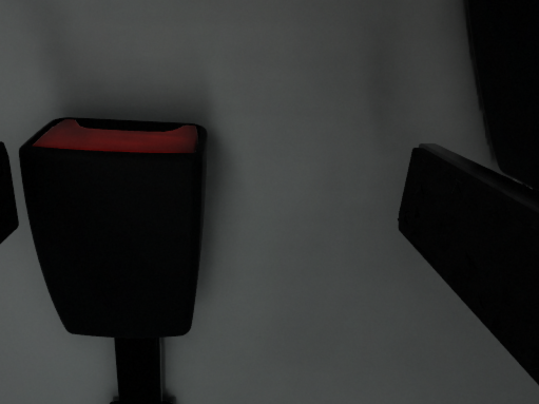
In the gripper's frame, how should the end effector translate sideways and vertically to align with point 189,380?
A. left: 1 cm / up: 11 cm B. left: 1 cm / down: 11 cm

B

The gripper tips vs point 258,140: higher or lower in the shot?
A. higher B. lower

B

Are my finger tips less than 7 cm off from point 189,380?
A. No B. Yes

A

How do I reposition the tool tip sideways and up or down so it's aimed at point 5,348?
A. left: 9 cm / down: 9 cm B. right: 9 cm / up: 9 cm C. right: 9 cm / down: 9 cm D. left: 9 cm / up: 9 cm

A

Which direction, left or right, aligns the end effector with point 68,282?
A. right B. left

B

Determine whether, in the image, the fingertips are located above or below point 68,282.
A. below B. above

B

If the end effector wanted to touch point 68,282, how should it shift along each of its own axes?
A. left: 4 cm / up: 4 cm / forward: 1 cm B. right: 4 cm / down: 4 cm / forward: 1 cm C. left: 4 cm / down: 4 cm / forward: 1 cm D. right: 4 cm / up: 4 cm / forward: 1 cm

C

